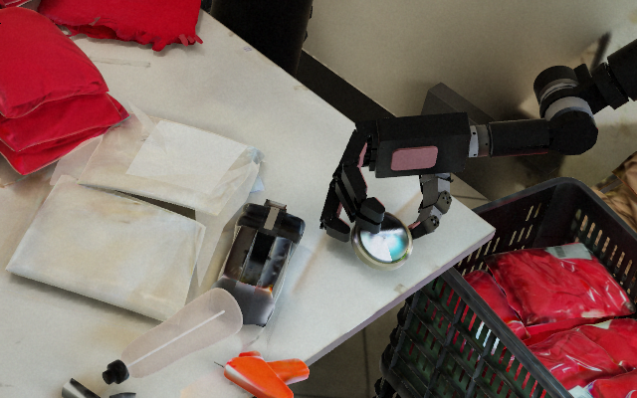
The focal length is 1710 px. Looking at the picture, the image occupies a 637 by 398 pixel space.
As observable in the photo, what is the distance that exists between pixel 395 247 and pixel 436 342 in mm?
496

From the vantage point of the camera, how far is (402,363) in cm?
296.9

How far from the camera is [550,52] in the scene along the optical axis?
359.0 cm

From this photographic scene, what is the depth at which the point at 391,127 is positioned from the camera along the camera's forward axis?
2403mm

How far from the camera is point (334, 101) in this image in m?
3.33

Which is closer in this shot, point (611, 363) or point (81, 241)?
point (81, 241)

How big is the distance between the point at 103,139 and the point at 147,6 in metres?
0.35

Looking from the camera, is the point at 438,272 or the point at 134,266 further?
the point at 438,272

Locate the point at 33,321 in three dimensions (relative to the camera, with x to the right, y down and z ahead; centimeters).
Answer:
(-37.5, 16.2, 224.4)

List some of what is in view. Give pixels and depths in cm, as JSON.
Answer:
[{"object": "bagged red garment", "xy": [538, 273], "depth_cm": 294.5}]

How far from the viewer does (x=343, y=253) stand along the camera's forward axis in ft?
8.04

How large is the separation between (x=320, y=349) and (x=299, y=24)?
0.77 meters

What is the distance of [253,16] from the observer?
284.2 cm

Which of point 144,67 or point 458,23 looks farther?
point 458,23

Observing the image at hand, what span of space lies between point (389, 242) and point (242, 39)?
20.75 inches

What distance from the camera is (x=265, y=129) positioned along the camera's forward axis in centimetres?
261.5

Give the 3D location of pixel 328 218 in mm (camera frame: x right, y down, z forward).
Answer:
(15, 27, 2414)

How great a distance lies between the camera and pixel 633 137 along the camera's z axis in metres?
3.54
